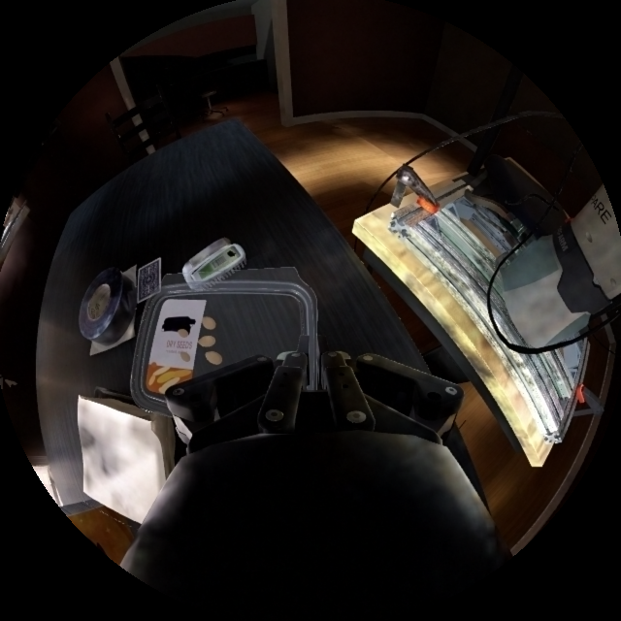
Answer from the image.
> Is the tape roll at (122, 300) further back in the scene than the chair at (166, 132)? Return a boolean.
False
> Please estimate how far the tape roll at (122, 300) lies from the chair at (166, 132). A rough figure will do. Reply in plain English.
It comes to 141 centimeters.
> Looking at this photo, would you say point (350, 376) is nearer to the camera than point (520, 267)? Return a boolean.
True
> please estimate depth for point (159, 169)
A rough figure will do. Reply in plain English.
Maybe 54 centimeters.
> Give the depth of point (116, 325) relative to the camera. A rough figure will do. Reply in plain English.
Depth: 29 centimeters.
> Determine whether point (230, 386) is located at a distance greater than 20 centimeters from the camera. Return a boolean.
False
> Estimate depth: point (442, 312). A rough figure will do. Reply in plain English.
Roughly 28 centimeters from the viewpoint.
